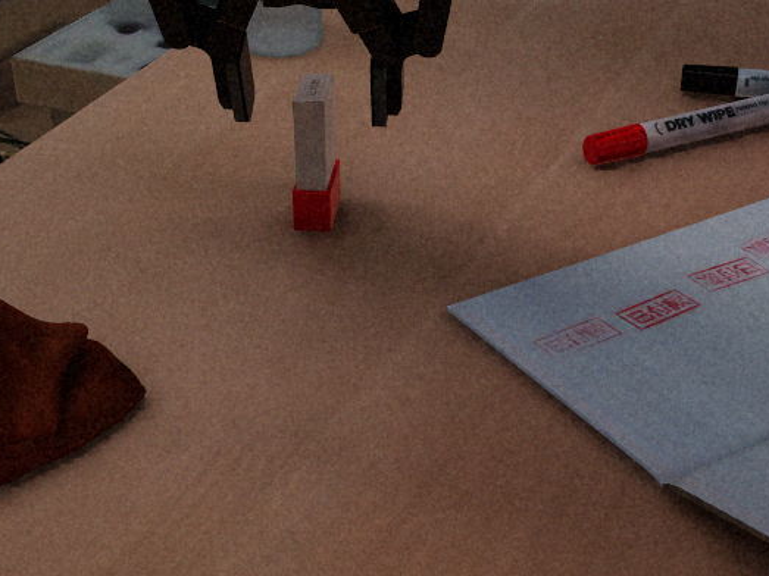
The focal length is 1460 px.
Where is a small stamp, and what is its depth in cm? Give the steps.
Pixel: (315, 130)
Endpoints: (316, 73), (316, 231)
Size in the image = 231 − 73 = 158 px
Actual size ≈ 7.4 cm
Depth = focal length × actual size / size in the image = 1460 × 7.4 / 158 = 68.4 cm
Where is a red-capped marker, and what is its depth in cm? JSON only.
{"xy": [762, 112], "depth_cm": 79.8}
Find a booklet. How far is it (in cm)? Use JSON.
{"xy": [738, 359], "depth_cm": 61.4}
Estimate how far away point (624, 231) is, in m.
0.71
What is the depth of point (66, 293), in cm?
66.5
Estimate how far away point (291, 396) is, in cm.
60.0
